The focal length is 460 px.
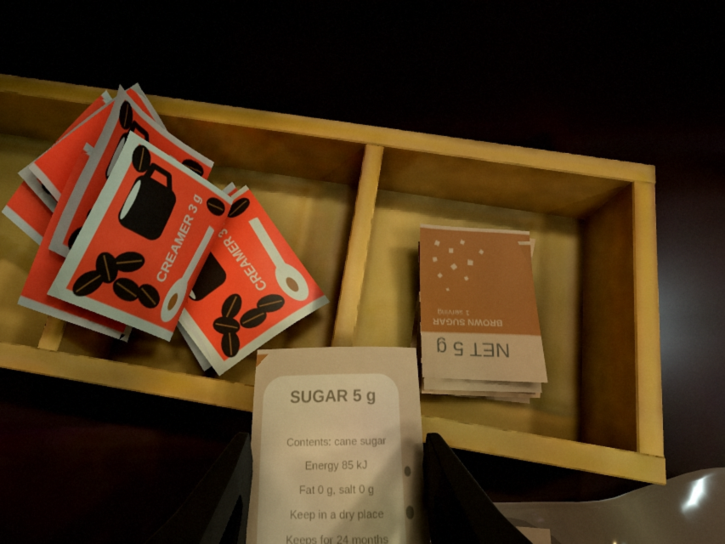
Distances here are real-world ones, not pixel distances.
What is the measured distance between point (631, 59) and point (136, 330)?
305 mm

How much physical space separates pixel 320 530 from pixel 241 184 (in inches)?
6.32

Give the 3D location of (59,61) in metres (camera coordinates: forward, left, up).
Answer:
(0.261, 0.177, 0.123)

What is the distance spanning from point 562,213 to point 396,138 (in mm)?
92

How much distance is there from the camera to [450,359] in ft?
0.628

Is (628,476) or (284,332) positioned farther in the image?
(284,332)

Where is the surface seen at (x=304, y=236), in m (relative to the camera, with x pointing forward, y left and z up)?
(0.220, 0.028, 0.017)

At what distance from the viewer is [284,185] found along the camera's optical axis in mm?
228

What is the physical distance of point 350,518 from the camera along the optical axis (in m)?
0.122

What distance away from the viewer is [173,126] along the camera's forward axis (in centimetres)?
20.0

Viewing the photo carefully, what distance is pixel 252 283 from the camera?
0.188 m

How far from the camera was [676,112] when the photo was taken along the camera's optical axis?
0.268m

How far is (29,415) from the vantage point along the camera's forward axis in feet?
0.672

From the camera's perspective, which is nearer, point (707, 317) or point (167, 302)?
point (167, 302)

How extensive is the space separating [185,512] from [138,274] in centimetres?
9.7

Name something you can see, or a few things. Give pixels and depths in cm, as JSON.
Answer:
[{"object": "red creamer packet", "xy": [130, 275], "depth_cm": 15.9}]

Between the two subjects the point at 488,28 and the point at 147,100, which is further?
the point at 488,28

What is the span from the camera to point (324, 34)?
0.274 metres
